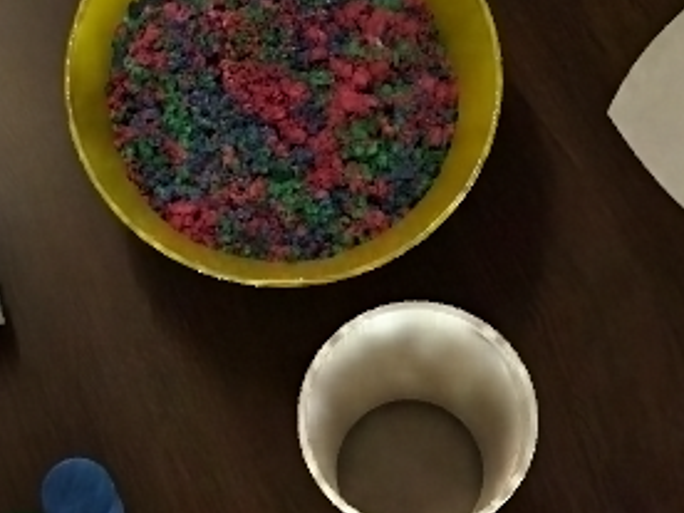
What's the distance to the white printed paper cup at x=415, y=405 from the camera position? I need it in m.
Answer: 1.23 meters.
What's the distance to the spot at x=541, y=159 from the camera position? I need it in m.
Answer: 1.26 meters.
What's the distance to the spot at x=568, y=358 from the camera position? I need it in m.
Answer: 1.24 meters.
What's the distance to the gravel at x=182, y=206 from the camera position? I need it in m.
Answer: 1.21 meters.
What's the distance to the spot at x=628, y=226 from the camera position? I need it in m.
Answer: 1.25 meters.
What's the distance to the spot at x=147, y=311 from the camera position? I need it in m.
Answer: 1.24 meters.
